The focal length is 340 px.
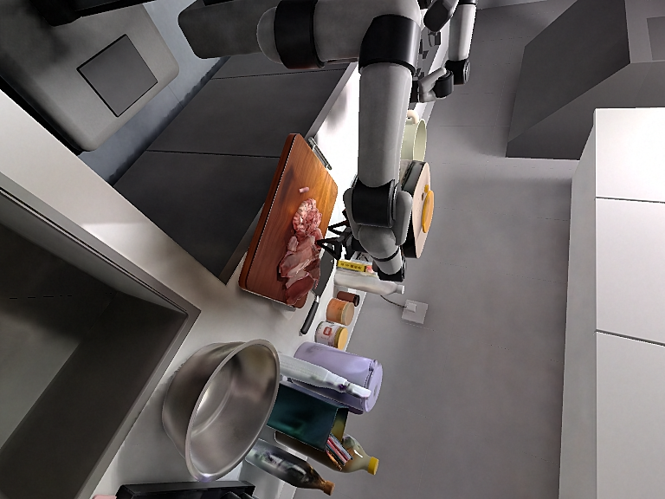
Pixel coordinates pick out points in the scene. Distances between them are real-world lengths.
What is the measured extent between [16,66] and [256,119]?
606mm

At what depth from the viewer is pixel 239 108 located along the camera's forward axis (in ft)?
4.043

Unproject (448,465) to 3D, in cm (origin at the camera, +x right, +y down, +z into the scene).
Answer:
(35.5, 65.9, 102.5)

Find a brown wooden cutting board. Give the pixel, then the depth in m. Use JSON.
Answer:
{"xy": [317, 178], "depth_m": 0.935}

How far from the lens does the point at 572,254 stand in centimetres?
123.7

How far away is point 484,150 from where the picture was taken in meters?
1.719

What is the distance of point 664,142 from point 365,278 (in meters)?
1.032

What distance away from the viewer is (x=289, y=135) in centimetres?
81.7

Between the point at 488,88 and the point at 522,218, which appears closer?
the point at 522,218

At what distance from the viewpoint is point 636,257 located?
0.883 m

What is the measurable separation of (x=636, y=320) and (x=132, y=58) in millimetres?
1553

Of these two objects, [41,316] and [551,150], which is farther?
[551,150]

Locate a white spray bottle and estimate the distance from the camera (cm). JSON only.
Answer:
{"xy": [313, 378], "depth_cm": 86.1}

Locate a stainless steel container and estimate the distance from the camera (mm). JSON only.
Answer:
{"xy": [224, 395], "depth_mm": 758}

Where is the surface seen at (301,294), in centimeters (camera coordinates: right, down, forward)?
(-8.3, 12.1, 91.1)

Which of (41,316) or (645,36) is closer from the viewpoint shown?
(41,316)

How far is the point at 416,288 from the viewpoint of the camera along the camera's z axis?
54.50 inches

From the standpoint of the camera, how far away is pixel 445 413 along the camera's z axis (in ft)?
3.625

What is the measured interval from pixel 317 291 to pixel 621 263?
0.839 m

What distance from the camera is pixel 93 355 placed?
0.636 metres

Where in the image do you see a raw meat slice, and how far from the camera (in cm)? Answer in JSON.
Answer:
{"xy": [306, 282], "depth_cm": 90.0}
